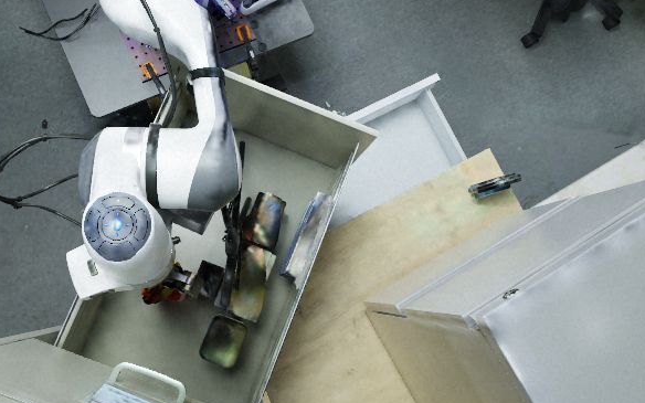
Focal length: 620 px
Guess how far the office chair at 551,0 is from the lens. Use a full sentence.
By my estimate, the office chair at 551,0 is 235 cm from the camera.
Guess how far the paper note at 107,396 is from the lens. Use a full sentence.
By my estimate, the paper note at 107,396 is 66 cm from the camera.
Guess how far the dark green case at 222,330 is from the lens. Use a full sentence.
By my estimate, the dark green case at 222,330 is 104 cm from the camera.
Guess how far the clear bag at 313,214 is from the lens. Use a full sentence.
By my estimate, the clear bag at 313,214 is 106 cm from the camera.
